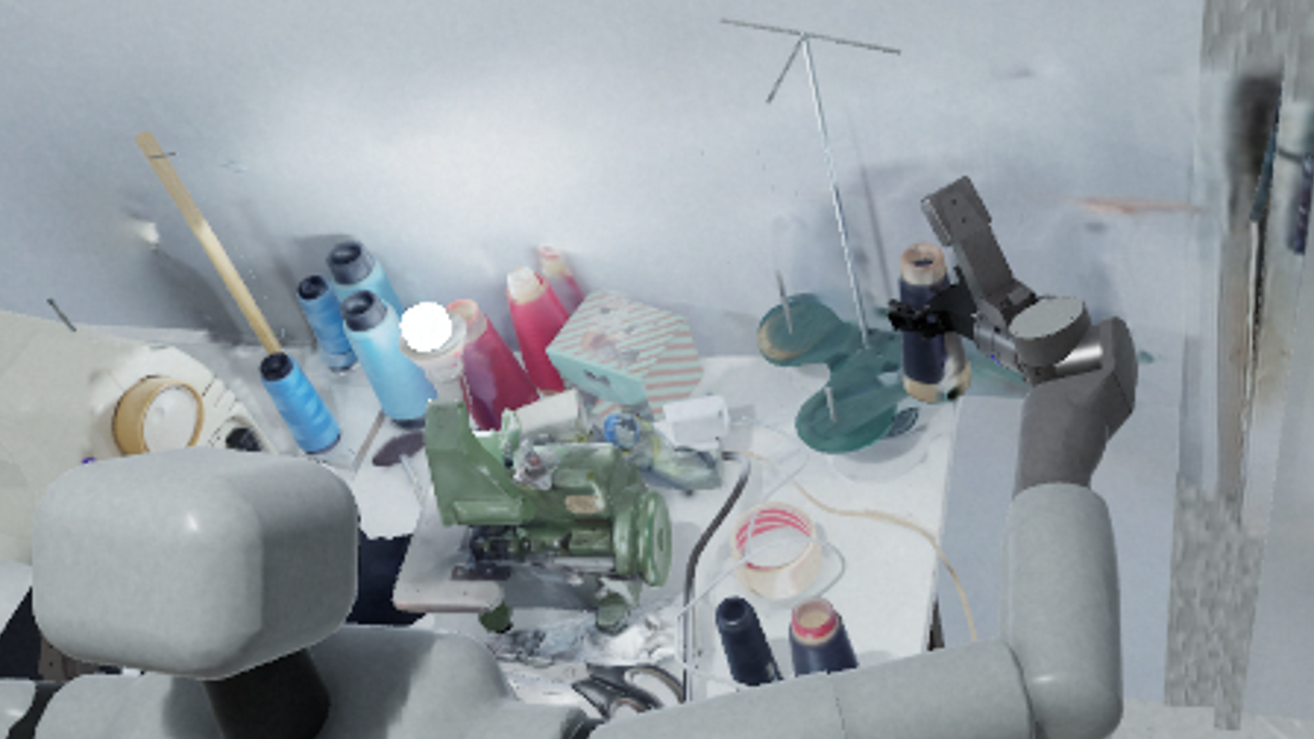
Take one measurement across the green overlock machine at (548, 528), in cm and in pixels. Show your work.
Physical size ≈ 26.5 cm
Edge pixels: (422, 507), (670, 550)
Size in pixels = √((670 - 422)² + (550 - 507)²) = 252 px
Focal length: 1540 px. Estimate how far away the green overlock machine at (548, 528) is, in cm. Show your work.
Depth = focal length × physical size / size in pixels = 1540 × 26.5 / 252 = 161.9 cm
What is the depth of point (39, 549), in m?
0.87
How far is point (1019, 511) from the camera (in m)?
1.14
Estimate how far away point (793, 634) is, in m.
1.38
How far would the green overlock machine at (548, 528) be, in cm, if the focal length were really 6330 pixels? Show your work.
Depth = focal length × physical size / size in pixels = 6330 × 26.5 / 252 = 665.7 cm
